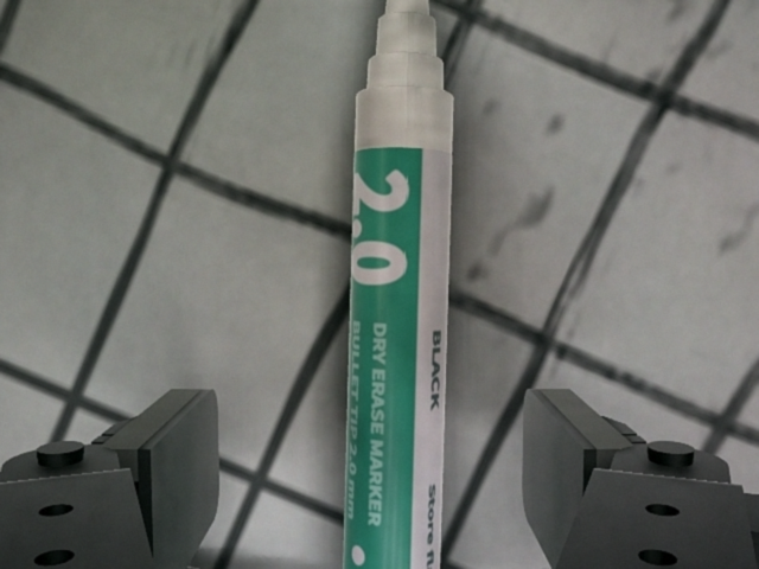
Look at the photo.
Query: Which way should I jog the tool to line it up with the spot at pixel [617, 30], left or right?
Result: The spot at pixel [617, 30]? right.
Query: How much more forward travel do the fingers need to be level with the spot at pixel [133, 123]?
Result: Approximately 2.0 cm.
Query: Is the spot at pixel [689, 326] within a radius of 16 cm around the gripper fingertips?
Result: yes
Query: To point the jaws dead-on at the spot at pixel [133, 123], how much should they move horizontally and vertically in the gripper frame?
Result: Move 4.4 cm left and 5.6 cm up.
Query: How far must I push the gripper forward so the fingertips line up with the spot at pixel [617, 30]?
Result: 2.1 cm from the fingertips.
